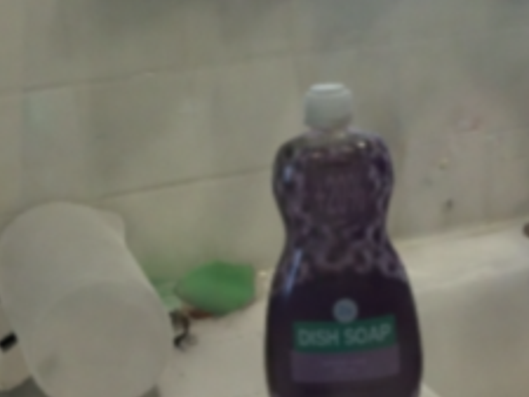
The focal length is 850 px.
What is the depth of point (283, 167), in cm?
50.1
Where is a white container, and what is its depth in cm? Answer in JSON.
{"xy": [64, 271], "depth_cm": 64.6}
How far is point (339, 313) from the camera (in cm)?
52.3
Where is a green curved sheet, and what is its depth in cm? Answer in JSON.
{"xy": [229, 280], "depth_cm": 84.3}
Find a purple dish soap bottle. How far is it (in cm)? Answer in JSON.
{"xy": [325, 172], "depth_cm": 49.4}
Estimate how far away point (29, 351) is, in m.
0.626
